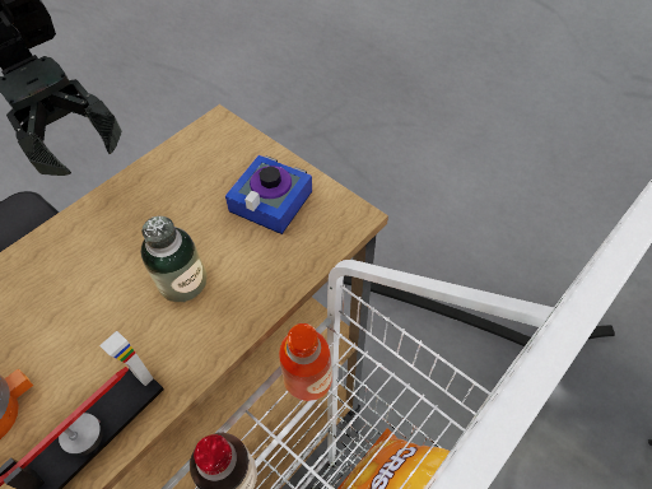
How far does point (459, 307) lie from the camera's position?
1.795 metres

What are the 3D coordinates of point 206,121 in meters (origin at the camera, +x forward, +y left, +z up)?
(0.963, 0.206, 0.212)

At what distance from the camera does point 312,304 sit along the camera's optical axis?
4.005ft

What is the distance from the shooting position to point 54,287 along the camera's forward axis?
77.4 cm

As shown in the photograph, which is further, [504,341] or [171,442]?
[504,341]

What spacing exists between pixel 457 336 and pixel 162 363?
120.7 centimetres

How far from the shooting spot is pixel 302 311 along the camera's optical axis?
121.2 centimetres

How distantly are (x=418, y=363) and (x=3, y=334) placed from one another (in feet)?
3.965

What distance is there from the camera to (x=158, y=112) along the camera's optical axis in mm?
2343

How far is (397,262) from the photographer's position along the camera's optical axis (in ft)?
6.220

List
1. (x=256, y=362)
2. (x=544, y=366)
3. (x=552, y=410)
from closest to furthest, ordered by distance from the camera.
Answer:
1. (x=544, y=366)
2. (x=256, y=362)
3. (x=552, y=410)

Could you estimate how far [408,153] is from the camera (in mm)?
2191

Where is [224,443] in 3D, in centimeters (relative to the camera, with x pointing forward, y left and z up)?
(58.8, 10.7, -21.0)

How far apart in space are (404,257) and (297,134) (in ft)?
2.350

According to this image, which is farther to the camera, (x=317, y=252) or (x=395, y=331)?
(x=395, y=331)

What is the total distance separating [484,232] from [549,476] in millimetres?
816

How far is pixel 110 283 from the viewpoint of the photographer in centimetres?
77.7
